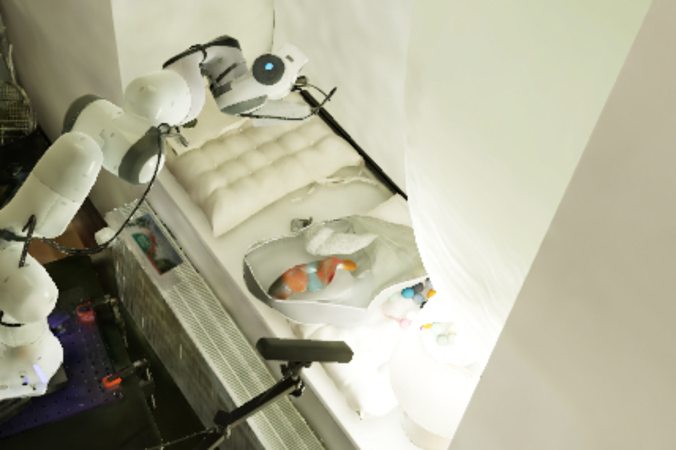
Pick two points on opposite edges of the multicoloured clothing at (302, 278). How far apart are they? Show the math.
Physical span ≈ 21.5 cm
Opposite edges: (268, 288), (356, 264)
Span in the image = √((356 − 268)² + (288 − 264)²) = 91 px
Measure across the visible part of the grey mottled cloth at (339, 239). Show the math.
Physical span ≈ 15.8 cm
Opposite edges: (303, 239), (372, 239)
Span in the image = 372 − 303 = 69 px
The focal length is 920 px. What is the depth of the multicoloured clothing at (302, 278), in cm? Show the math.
Depth = focal length × physical span ÷ span in the image = 920 × 21.5 ÷ 91 = 217.4 cm
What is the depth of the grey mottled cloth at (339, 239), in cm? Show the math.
Depth = focal length × physical span ÷ span in the image = 920 × 15.8 ÷ 69 = 210.7 cm
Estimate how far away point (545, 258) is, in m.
1.107
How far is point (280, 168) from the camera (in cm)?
228.3
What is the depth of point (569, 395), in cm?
118.5
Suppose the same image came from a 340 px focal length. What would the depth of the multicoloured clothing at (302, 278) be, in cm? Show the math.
Depth = focal length × physical span ÷ span in the image = 340 × 21.5 ÷ 91 = 80.3 cm
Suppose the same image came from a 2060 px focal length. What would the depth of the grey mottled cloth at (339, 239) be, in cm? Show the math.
Depth = focal length × physical span ÷ span in the image = 2060 × 15.8 ÷ 69 = 471.7 cm
